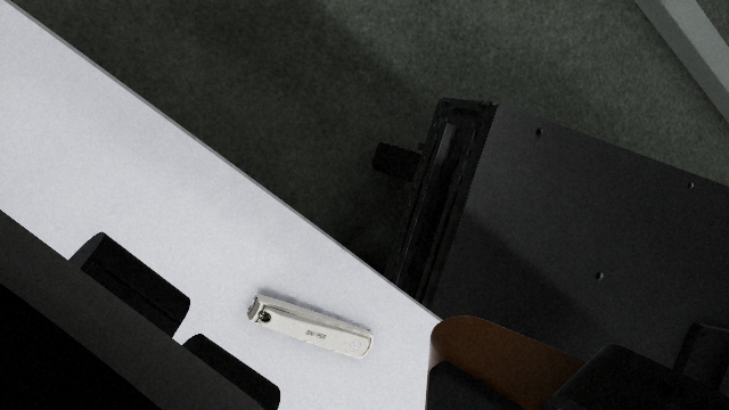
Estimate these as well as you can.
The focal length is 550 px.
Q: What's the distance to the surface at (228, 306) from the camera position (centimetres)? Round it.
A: 26 cm
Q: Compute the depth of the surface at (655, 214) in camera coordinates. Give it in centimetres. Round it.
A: 67 cm
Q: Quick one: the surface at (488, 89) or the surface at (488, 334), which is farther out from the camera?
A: The surface at (488, 89)
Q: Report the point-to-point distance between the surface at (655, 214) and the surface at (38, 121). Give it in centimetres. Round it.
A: 66 cm
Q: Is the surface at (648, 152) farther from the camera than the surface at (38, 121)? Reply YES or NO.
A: YES
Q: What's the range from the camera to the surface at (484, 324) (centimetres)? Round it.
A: 11 cm
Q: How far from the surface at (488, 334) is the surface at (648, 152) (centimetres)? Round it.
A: 122 cm
